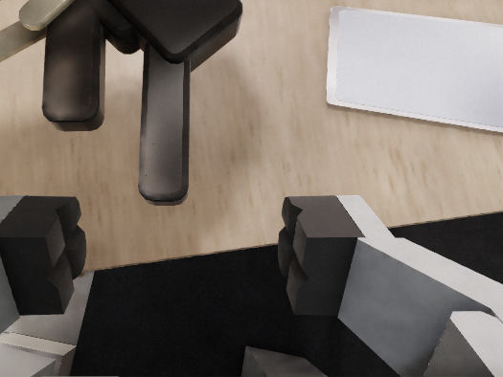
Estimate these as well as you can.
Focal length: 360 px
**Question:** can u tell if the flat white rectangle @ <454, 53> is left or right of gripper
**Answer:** right

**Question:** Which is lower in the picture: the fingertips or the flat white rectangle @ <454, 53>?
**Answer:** the fingertips

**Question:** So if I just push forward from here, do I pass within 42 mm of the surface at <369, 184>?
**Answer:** no

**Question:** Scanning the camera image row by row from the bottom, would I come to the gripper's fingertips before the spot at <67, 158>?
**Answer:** yes

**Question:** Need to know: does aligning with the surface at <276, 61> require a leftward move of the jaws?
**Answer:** no

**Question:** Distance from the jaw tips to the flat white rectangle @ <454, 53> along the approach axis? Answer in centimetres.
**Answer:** 12.7 cm

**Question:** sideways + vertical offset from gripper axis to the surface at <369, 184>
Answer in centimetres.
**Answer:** 8.4 cm to the right / 3.4 cm down

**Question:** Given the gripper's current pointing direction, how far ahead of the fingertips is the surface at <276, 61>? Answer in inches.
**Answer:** 4.9 in

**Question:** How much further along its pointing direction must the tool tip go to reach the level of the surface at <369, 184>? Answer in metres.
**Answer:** 0.085 m

